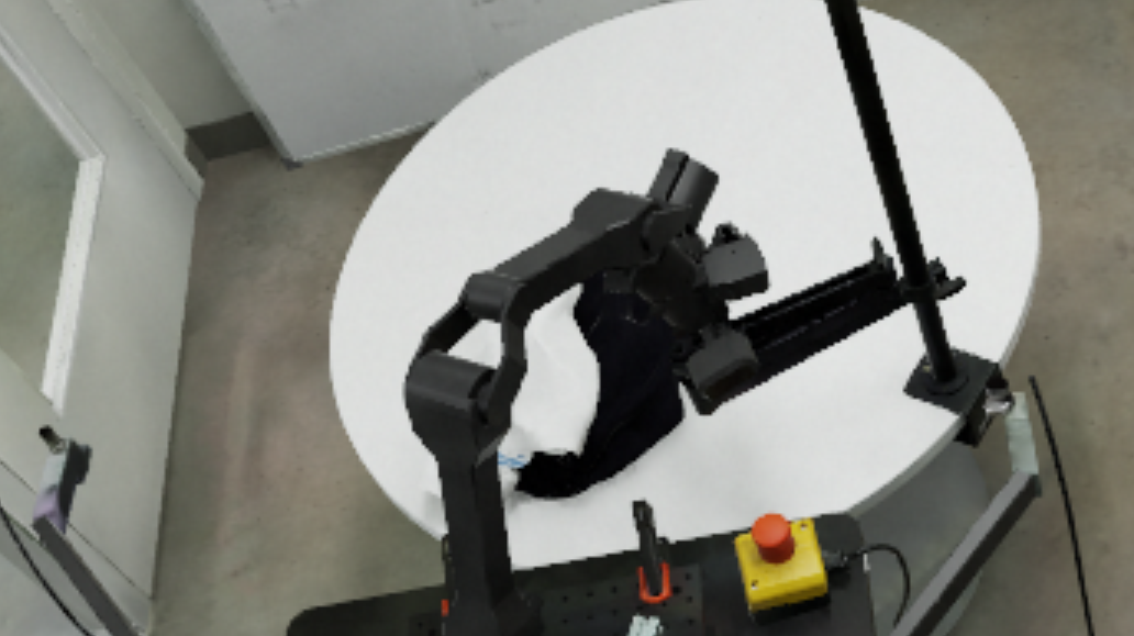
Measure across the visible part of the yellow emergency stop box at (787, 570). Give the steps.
Real size ≈ 10.8 cm
Edge pixels: (742, 583), (847, 554)
Size in pixels = sqrt((847 - 742)^2 + (583 - 554)^2) = 109 px
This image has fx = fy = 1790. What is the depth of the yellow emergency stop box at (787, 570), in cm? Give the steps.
Depth = focal length * real size / size in pixels = 1790 * 10.8 / 109 = 177.4 cm
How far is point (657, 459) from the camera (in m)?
2.04
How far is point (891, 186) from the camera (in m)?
1.73
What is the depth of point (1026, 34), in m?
3.29
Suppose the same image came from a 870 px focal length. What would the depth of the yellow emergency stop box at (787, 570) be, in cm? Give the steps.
Depth = focal length * real size / size in pixels = 870 * 10.8 / 109 = 86.2 cm
